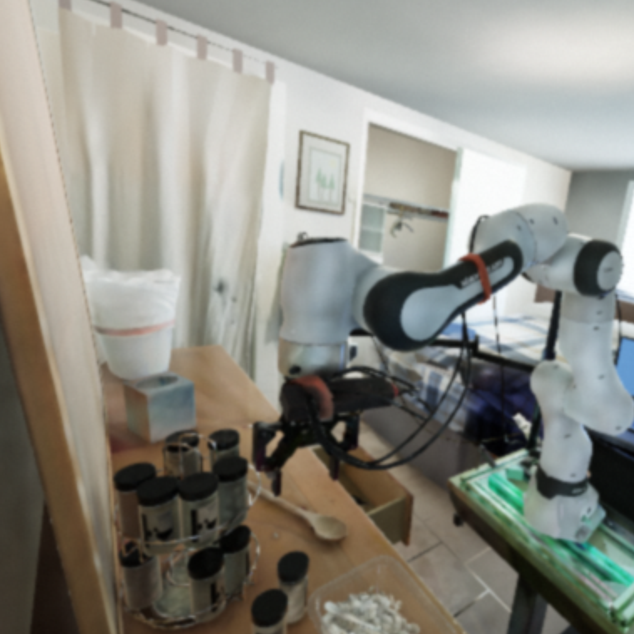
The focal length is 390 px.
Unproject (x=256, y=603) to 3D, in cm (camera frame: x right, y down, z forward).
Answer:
(-5.4, 37.3, 56.1)

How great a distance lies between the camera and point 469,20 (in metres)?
1.416

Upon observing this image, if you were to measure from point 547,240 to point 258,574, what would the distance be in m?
0.731

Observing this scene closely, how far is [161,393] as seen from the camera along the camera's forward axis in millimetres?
1117

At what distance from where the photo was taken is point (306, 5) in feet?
5.515

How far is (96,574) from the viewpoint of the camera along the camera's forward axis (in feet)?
1.598

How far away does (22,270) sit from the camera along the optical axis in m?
0.400

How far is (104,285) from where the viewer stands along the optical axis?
53.47 inches

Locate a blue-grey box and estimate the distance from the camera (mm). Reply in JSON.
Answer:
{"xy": [173, 403], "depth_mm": 1142}

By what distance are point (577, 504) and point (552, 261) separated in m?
0.577

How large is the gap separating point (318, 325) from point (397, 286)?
0.116 meters

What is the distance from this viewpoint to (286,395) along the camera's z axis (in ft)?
1.539

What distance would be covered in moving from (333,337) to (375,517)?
27.28 inches

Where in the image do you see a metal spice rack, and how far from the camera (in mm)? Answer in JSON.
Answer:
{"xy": [174, 589], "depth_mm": 696}

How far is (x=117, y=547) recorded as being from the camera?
2.669 ft

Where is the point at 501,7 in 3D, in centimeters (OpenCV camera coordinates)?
(67.9, -111.2, 127.1)
